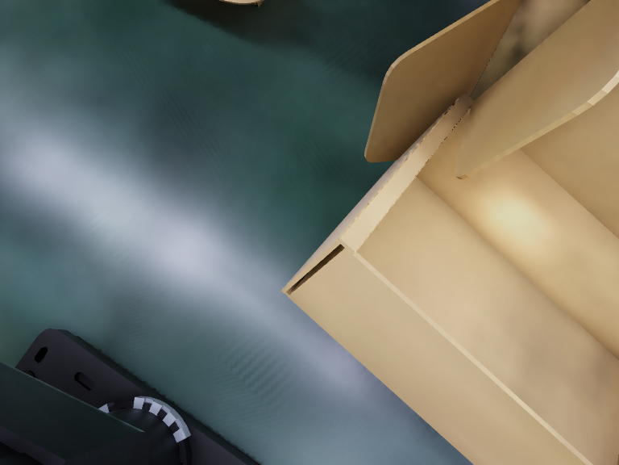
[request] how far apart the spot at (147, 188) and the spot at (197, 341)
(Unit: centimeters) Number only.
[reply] 12.3
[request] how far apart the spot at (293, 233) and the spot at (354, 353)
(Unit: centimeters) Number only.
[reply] 13.5
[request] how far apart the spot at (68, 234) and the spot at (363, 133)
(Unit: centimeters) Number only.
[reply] 23.6
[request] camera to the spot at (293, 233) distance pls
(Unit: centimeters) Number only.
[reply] 29.0
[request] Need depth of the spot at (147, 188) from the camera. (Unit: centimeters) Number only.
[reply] 31.0
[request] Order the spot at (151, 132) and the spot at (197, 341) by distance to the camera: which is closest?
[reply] spot at (197, 341)
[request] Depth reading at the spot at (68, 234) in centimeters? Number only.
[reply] 30.5
